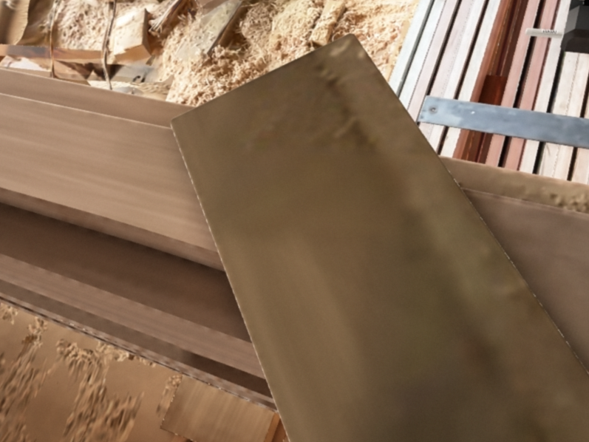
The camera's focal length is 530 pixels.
Between the surface at 468,27 and the wooden batten located at 329,210, the one more in the foreground is the wooden batten located at 329,210.
The slat located at 558,60 appears at a camera distance of 27.0 inches.
The 3D distance between the slat located at 558,60 and the wooden batten located at 329,210 comes to 27.6 inches.
Measured from the camera, the surface at 25,199 is 6.2 inches away.
The camera is separated from the surface at 103,218 by 5.7 inches.
